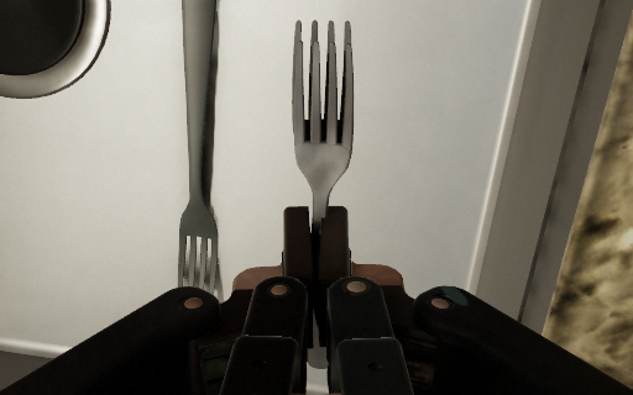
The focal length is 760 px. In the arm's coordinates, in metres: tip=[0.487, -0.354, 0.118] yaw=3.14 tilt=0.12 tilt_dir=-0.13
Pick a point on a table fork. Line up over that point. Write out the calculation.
Table fork: at (203, 20)
Where the gripper would land: (361, 54)
Offset right in the picture ≈ -0.075 m
Offset up in the picture ≈ 0.016 m
Picture right, in the arm's axes = (cos(yaw), sin(yaw)) = (cos(3.14), sin(3.14)) = (-1.000, 0.002)
Picture up, in the arm's axes = (-sin(yaw), cos(yaw)) = (-0.002, -1.000)
Move = offset right * picture right + offset up * picture up = -0.075 * (-1.000, 0.002) + 0.016 * (-0.002, -1.000) = (0.075, -0.016) m
Target = tip + move = (0.487, -0.354) + (0.075, -0.016) = (0.562, -0.370) m
Length of the move = sqrt(0.075^2 + (-0.016)^2) = 0.077 m
Lined up to begin with (within 0.02 m)? 0.077 >= 0.02, so no
